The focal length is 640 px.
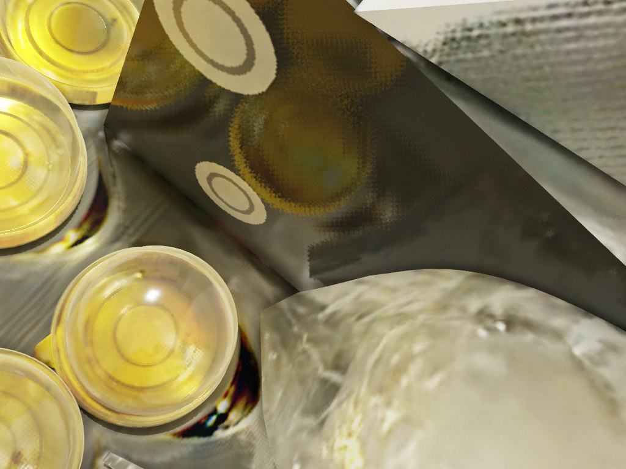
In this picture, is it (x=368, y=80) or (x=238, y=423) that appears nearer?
(x=368, y=80)

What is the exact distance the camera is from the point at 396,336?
7.11 inches

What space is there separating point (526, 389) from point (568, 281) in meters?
0.03

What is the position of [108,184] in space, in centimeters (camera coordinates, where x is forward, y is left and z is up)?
(26.6, 8.4, 2.1)

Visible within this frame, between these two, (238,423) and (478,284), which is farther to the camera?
(238,423)

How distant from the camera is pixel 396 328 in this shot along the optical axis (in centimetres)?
18.6

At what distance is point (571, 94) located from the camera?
0.14 meters

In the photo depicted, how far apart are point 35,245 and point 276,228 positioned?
9.2cm

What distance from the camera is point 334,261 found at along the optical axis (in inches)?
9.64

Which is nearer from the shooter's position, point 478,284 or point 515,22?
point 515,22

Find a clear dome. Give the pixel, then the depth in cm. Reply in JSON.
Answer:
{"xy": [186, 355], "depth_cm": 21.4}

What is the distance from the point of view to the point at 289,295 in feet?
0.94

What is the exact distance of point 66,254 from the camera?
0.824 feet

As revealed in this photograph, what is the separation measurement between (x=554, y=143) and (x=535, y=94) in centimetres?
1.9

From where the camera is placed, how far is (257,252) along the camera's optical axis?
28.1cm

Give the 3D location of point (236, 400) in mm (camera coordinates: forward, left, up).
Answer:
(263, 31, -68)

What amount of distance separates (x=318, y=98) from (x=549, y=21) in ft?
0.21

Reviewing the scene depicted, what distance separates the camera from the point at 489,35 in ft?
0.44
